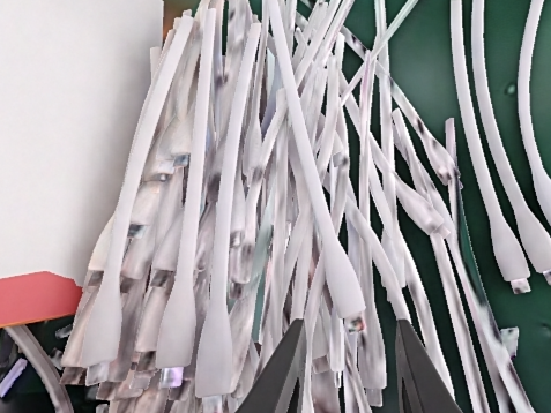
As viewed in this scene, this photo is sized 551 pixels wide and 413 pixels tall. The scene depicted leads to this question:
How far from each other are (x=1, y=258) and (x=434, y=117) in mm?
212

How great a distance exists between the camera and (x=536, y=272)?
0.146 metres

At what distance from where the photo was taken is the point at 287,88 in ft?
0.597

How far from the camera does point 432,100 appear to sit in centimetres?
18.5

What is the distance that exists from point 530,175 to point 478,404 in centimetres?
11.3

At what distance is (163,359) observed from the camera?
149mm

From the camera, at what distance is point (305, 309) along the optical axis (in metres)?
0.161

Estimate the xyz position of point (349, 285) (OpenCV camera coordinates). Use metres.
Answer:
(0.036, 0.032, 0.144)

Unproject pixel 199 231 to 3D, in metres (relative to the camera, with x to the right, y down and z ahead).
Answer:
(-0.028, 0.009, 0.173)

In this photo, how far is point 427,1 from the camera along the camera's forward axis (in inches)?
7.81

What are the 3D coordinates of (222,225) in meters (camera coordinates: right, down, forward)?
(-0.017, 0.006, 0.163)

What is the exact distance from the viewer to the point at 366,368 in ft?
0.500

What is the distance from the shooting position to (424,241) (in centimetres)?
17.3

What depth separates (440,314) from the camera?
16.3 centimetres
